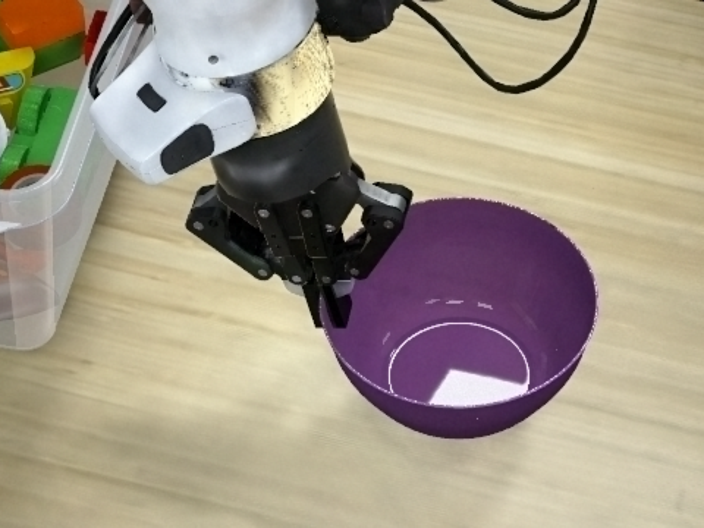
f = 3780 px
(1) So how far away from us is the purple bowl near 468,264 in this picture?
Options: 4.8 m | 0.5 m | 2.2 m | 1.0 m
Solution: 2.2 m
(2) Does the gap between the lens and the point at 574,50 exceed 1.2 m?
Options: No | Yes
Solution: Yes
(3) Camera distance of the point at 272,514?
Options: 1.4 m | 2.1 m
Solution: 2.1 m
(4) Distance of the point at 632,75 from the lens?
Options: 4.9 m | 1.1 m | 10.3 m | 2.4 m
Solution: 2.4 m
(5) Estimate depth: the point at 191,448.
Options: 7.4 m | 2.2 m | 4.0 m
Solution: 2.2 m
